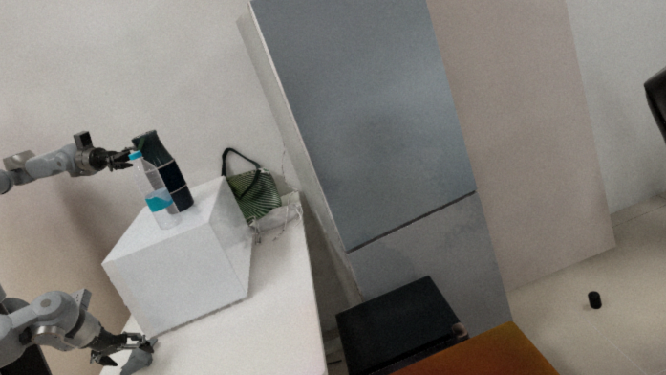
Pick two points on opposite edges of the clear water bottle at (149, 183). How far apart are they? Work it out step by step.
Actual span ~ 21.2 cm
Edges: (136, 158), (173, 227)
Span in pixels = sqrt((173 - 136)**2 + (227 - 158)**2) = 78 px
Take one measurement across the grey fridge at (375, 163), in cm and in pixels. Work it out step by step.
Actual span ~ 62.3 cm
Edges: (303, 189), (462, 133)
Span in pixels = sqrt((462 - 303)**2 + (189 - 133)**2) = 169 px
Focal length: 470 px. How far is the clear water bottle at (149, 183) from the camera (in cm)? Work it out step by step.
Distance = focal length * actual span / span in pixels = 470 * 21.2 / 78 = 127.7 cm
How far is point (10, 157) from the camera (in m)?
1.661
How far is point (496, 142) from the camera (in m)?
1.922
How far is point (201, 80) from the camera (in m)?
1.930
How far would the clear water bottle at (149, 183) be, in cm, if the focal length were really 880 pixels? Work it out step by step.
Distance = focal length * actual span / span in pixels = 880 * 21.2 / 78 = 239.2 cm
